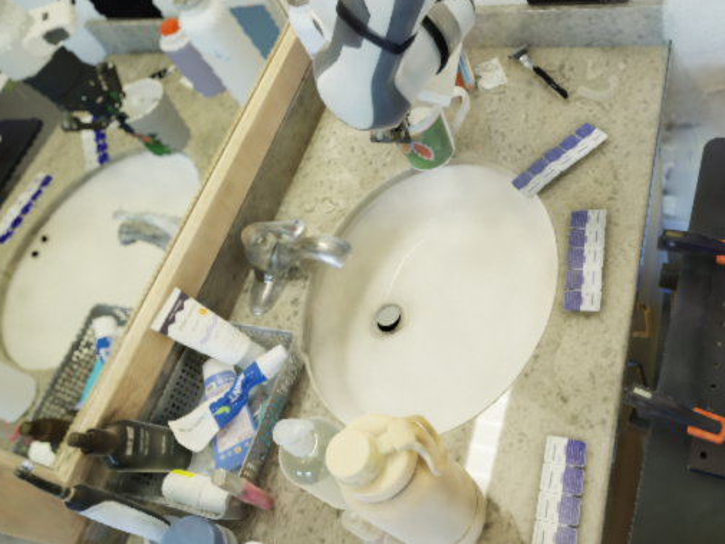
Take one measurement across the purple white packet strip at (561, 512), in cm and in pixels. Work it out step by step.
True span ~ 4.5 cm
Opposite edges: (536, 508), (579, 515)
Span in pixels = sqrt((579 - 536)**2 + (515 - 508)**2) = 44 px
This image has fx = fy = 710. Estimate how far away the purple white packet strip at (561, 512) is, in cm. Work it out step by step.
Distance from the camera = focal length * true span / span in pixels = 710 * 4.5 / 44 = 72.6 cm
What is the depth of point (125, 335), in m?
0.853
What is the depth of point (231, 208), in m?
0.997
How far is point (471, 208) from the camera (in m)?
1.125
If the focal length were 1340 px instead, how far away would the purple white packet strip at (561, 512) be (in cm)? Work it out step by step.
Distance from the camera = focal length * true span / span in pixels = 1340 * 4.5 / 44 = 137.0 cm
